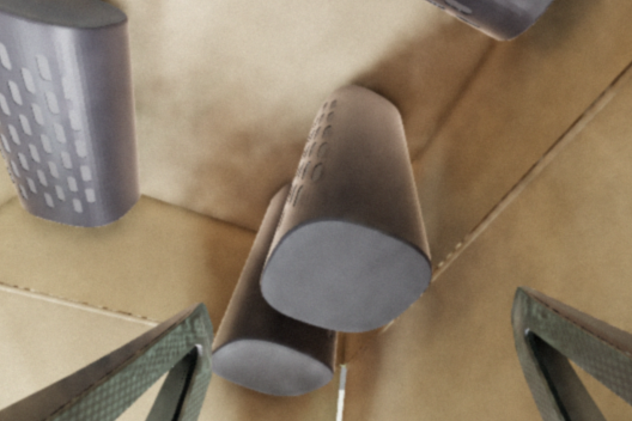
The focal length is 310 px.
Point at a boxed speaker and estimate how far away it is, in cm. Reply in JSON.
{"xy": [374, 267], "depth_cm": 16.6}
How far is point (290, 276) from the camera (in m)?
0.174
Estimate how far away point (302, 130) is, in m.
0.339
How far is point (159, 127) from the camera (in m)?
0.343
